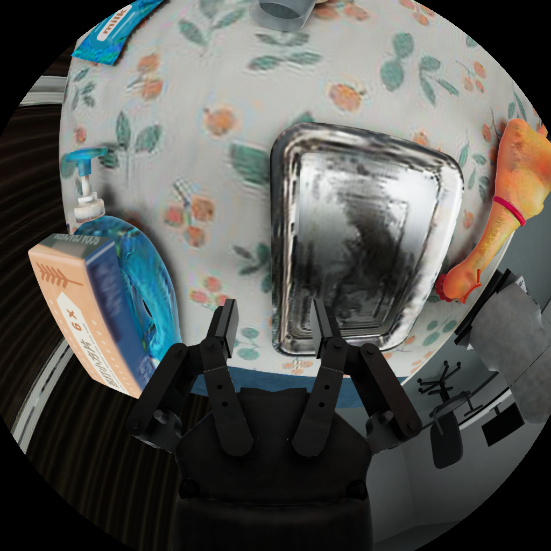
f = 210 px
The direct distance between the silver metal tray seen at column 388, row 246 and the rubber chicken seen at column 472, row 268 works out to 111 mm.
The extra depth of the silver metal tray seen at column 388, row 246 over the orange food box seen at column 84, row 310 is 72 mm.
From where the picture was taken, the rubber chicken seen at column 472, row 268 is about 164 mm away.
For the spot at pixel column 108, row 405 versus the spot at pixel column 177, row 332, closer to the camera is the spot at pixel column 177, row 332.
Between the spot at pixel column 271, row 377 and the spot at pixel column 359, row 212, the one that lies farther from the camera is the spot at pixel column 271, row 377.
